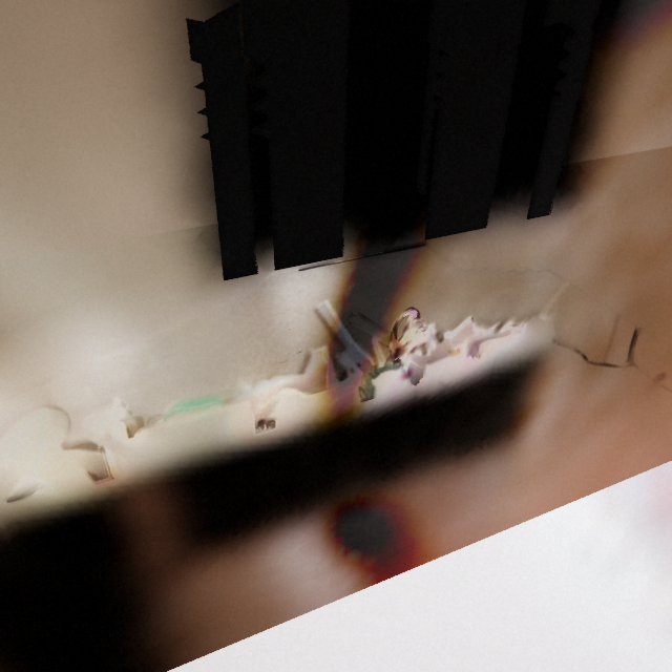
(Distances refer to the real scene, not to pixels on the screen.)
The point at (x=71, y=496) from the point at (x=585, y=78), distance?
4.3 feet
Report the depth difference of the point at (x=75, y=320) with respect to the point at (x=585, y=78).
-0.6 feet
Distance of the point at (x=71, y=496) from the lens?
4.0 feet
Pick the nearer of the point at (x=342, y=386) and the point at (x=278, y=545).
the point at (x=342, y=386)
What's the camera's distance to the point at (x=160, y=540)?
4.6 feet
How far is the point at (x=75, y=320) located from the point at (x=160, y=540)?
2.0 feet
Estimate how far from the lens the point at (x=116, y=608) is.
4.8 feet
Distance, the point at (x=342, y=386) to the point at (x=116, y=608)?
2.5 feet
